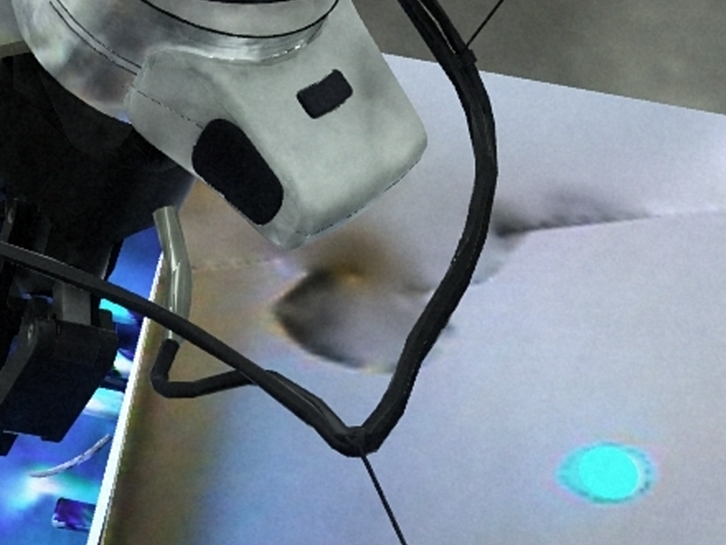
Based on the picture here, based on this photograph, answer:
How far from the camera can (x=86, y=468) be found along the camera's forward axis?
0.94 metres

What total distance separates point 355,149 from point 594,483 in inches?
10.99

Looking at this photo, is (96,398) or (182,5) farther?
(96,398)

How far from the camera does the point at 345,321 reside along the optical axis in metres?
0.94

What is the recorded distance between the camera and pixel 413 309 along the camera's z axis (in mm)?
954

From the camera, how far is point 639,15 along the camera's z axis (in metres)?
2.36

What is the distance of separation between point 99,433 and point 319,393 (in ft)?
0.32

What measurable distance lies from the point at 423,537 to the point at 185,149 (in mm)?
264

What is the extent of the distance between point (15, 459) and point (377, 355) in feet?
0.50

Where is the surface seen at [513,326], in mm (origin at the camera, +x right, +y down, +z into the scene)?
(62, 22, 956)

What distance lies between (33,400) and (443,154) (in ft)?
1.05

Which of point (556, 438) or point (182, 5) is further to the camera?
point (556, 438)

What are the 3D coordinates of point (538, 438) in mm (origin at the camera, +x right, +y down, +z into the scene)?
(70, 66, 923)

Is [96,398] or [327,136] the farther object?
[96,398]

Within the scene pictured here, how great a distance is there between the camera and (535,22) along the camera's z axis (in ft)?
7.65

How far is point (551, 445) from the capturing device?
92.2 centimetres

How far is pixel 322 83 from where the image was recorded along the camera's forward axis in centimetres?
67.8

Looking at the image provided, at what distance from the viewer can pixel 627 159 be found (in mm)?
1023

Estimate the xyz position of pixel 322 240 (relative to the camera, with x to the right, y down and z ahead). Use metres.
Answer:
(-0.017, -0.013, 0.969)

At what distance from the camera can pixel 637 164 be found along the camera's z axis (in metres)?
1.02

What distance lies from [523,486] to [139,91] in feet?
1.00
